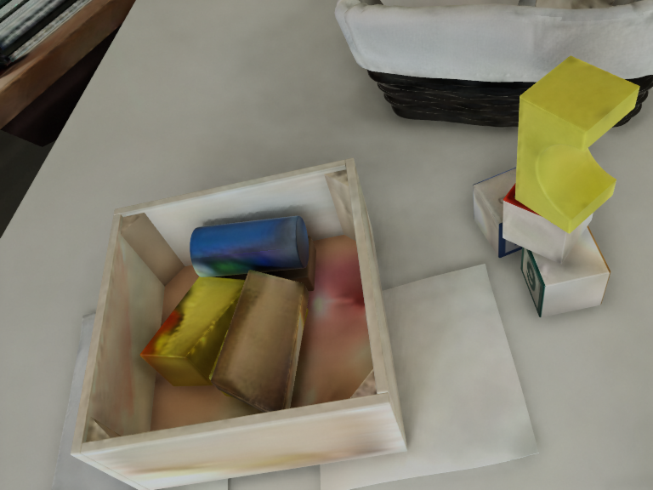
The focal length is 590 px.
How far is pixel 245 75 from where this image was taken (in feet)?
1.541

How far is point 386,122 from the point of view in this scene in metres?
0.403

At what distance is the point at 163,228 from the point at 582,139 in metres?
0.218

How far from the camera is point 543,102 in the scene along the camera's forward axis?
0.215 meters

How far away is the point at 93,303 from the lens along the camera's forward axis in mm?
370

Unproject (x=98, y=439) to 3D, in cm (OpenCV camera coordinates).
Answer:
(-9.4, 8.0, 24.4)

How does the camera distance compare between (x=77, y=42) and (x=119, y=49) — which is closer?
(x=119, y=49)

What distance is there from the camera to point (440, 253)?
333 mm

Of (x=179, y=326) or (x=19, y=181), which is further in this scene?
(x=19, y=181)

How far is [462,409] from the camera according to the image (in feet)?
0.913

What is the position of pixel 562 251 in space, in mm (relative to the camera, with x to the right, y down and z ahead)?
(107, 3, 269)

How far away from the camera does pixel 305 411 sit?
0.229 meters

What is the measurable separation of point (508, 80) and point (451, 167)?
0.062m

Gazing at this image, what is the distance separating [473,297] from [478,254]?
29 millimetres

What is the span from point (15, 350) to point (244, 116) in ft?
0.723

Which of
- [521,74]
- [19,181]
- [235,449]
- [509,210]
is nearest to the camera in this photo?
[235,449]

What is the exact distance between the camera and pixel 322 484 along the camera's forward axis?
0.273 metres
